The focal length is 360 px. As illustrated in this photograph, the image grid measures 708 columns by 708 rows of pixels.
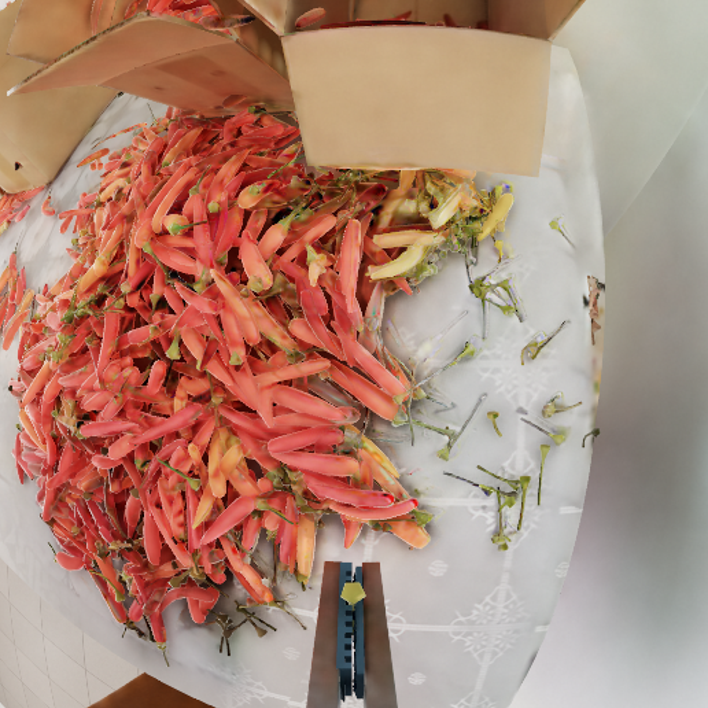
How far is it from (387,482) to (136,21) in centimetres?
26.8

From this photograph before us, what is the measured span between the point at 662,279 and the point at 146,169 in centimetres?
75.2

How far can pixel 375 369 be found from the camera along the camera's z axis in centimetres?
20.7

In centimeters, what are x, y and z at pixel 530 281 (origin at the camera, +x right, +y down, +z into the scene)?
(12.4, -4.9, 22.9)

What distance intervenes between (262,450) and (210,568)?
0.093 metres

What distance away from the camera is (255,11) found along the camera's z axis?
0.374 ft

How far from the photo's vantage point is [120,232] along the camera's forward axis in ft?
0.687

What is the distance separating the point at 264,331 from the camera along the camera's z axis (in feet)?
0.691

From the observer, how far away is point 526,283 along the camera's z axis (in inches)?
9.02

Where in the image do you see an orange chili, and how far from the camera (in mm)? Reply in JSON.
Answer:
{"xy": [308, 546], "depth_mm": 193}

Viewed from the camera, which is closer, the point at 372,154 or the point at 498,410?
the point at 372,154

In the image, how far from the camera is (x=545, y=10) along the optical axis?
113 mm

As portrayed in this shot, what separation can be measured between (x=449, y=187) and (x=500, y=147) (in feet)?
0.243

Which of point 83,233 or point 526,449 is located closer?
point 526,449

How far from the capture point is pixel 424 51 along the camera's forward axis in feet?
0.448

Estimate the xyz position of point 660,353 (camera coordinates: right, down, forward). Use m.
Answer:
(0.529, 0.009, 0.468)

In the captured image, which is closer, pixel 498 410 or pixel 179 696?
pixel 498 410

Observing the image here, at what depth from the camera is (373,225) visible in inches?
9.32
